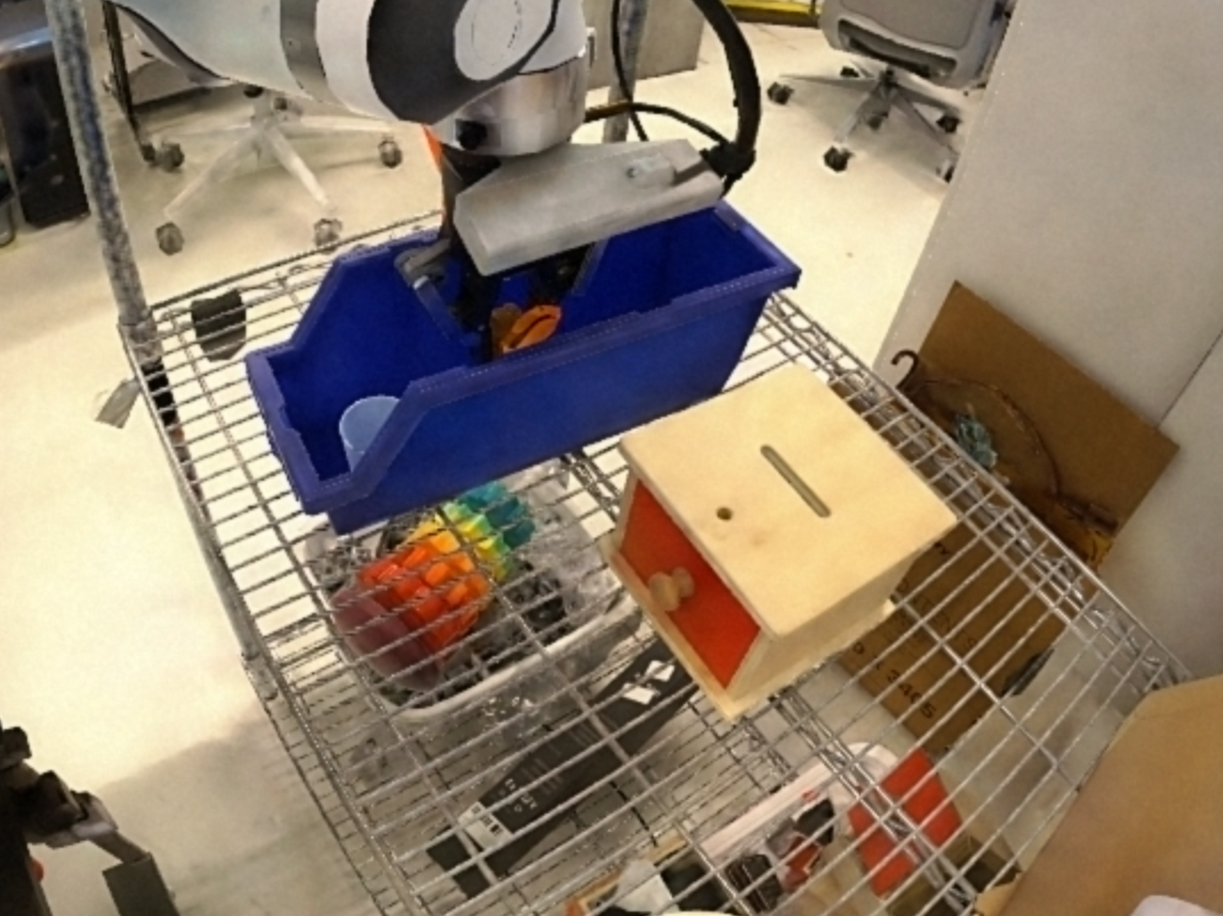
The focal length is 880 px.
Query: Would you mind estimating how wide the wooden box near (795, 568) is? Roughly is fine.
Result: Looks like 7 inches.
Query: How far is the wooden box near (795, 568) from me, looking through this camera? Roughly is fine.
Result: Somewhere near 18 inches.
